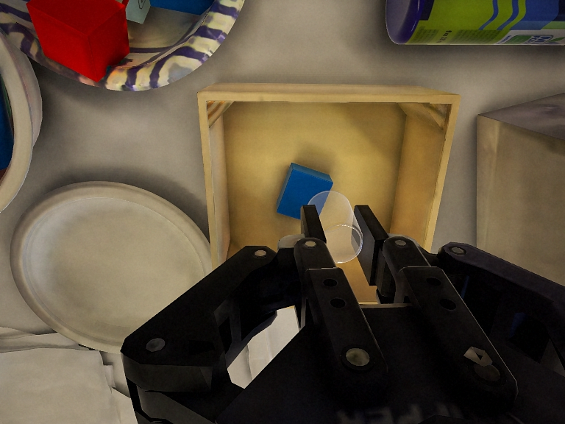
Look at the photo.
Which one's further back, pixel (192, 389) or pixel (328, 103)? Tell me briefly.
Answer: Looking at pixel (192, 389) and pixel (328, 103), the one further back is pixel (328, 103).
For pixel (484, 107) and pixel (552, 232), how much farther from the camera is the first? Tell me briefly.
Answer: Subtracting the depth of pixel (552, 232) from that of pixel (484, 107) gives 2.0 in.
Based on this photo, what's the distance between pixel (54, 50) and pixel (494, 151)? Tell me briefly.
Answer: The Euclidean distance from pixel (54, 50) to pixel (494, 151) measures 10.2 in.
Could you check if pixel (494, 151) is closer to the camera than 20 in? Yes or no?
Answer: Yes.
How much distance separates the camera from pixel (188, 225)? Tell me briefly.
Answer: From the viewpoint of this photo, pixel (188, 225) is 9.8 in away.
